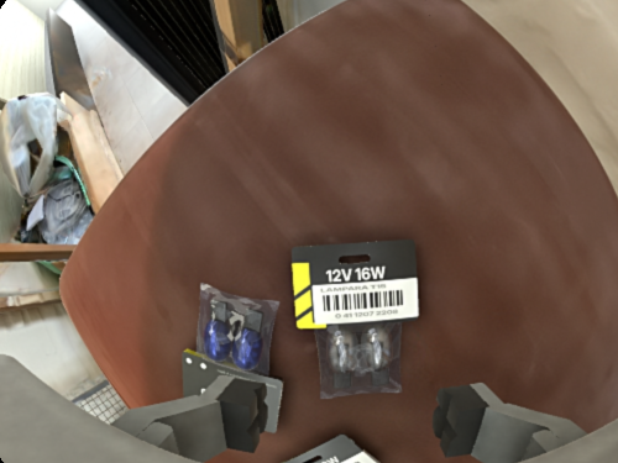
the packet seen at (356,321) range from camera:
0.123 m
the packet seen at (356,321) to point (474,80) dist:
0.155 m
distance from point (419,93) to point (440,183):
0.054 m
point (440,183) depth from viewpoint:
0.130 m
distance between point (308,120) and point (401,84):
0.057 m
Distance (point (507,308), point (187,125)):
0.215 m
point (474,80) camera range:
0.129 m
